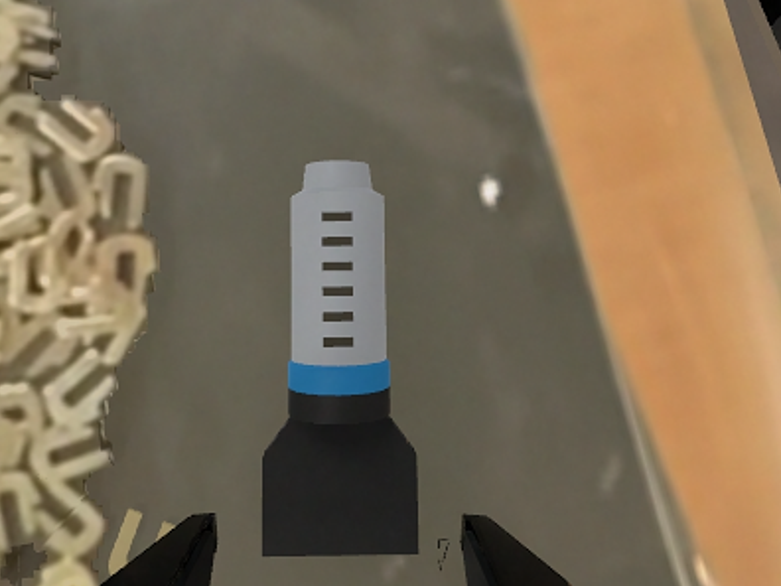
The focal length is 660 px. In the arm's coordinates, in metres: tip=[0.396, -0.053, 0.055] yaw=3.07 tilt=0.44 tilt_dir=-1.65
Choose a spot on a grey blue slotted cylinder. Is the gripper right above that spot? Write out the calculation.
Grey blue slotted cylinder: pixel (326, 464)
Going straight down, the gripper lands at: (339, 516)
Offset right in the picture ≈ -0.002 m
Offset up in the picture ≈ 0.007 m
Picture right, in the arm's axes = (cos(yaw), sin(yaw)) = (cos(3.07), sin(3.07)) = (-0.997, 0.072)
Picture up, in the arm's axes = (-sin(yaw), cos(yaw)) = (-0.072, -0.997)
Move = offset right × picture right + offset up × picture up = -0.002 × (-0.997, 0.072) + 0.007 × (-0.072, -0.997) = (0.001, -0.007) m
Target = tip + move = (0.396, -0.053) + (0.001, -0.007) = (0.397, -0.060) m
Length of the move = √(0.001² + (-0.007)²) = 0.007 m
Lined up (within 0.02 m)? 0.007 < 0.02, so yes
